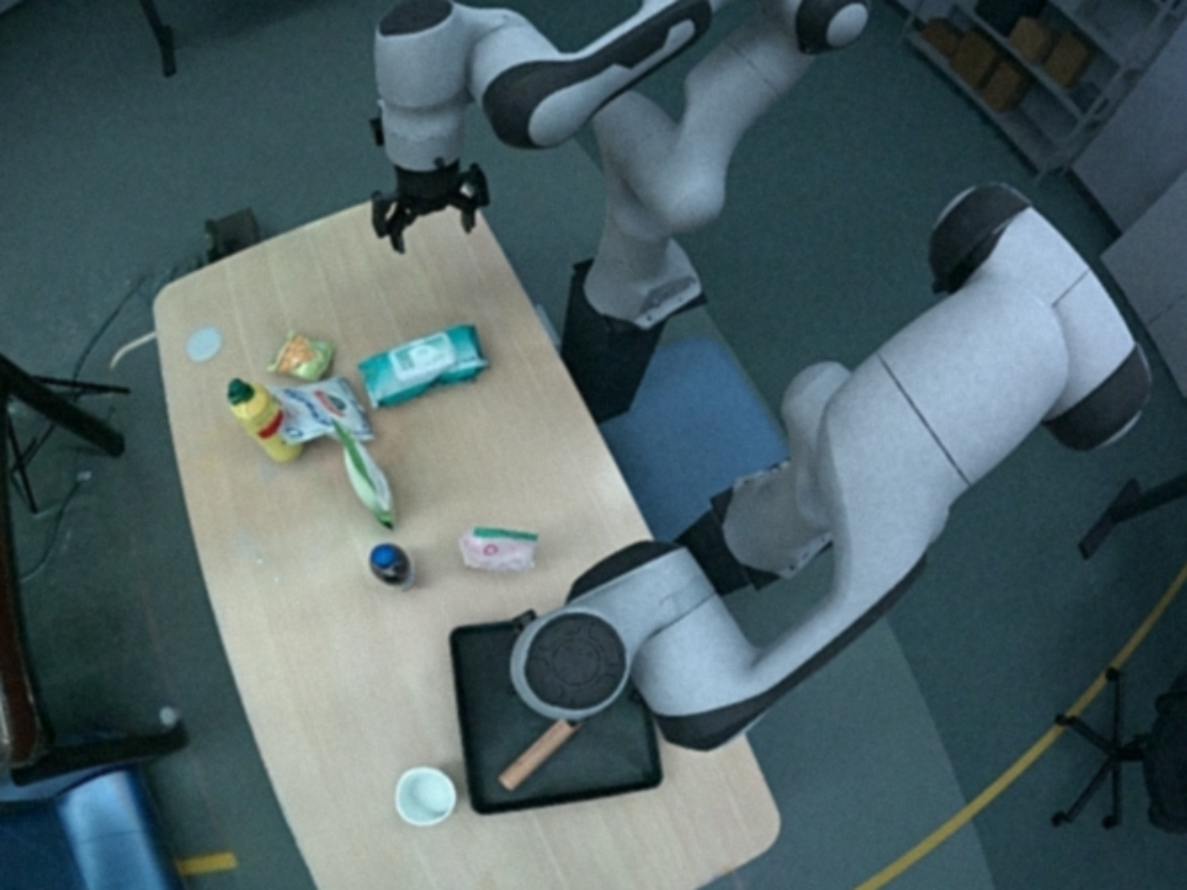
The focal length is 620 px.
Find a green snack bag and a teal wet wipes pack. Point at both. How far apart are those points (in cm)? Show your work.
Green snack bag: at (310, 367), depth ≈ 101.0 cm
Teal wet wipes pack: at (419, 362), depth ≈ 99.9 cm
Difference in the image plane ≈ 19.0 cm
Depth difference = 101.0 - 99.9 = 1.1 cm
Distance = √(difference in the image plane² + depth difference²) = √(19.0² + 1.1²) = 19.0 cm
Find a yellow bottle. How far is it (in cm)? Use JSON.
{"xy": [262, 410], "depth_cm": 82.4}
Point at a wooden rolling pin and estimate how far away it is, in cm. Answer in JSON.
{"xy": [531, 760], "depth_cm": 80.6}
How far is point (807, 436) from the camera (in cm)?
64.3
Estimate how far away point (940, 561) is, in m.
1.639
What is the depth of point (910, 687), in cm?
150.6
